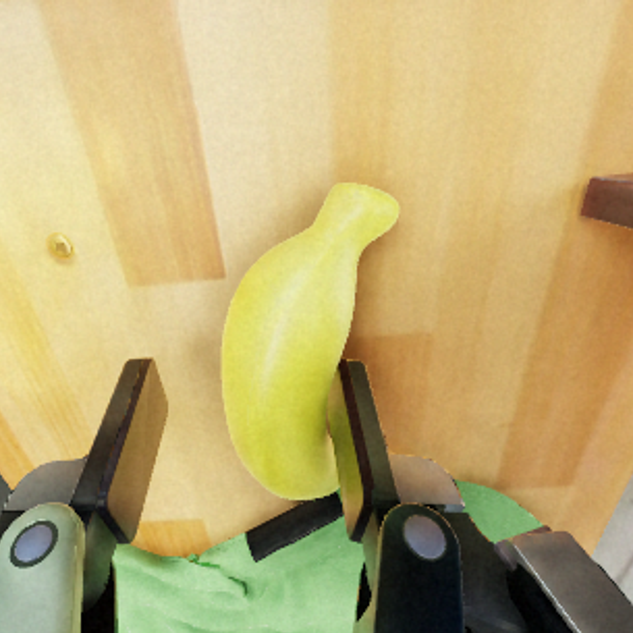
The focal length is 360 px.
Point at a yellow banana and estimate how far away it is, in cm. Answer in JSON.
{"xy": [293, 322], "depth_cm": 7.5}
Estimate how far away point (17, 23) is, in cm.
7.7
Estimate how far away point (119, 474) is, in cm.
7.1
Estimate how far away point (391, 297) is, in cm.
10.5
